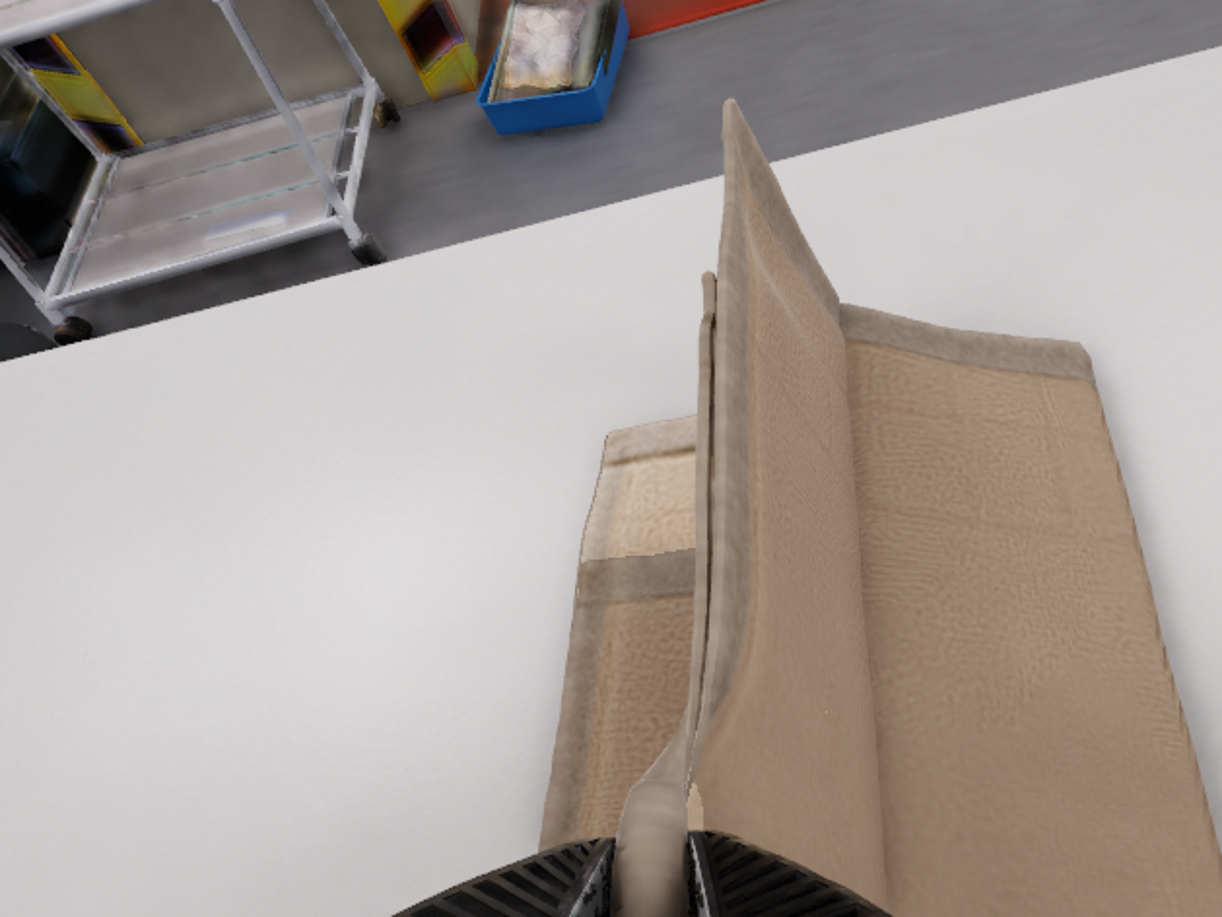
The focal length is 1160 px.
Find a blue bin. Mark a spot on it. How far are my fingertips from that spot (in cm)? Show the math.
Where the fingertips would meet: at (655, 872), depth ≈ 16.4 cm
Blue bin: at (562, 88), depth ≈ 193.4 cm
Forward = object depth - fingertip depth = 193.4 - 16.4 = 177.0 cm
Right of the fingertips ≈ -27.9 cm
Down from the fingertips ≈ -67.3 cm
Distance = sqrt(forward^2 + right^2 + down^2) = sqrt(177.0^2 + (-27.9)^2 + (-67.3)^2) = 191.4 cm
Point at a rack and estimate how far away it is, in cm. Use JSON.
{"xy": [290, 199], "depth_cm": 188.7}
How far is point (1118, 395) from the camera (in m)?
0.357
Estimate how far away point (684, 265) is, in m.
0.442
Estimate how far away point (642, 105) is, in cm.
194.6
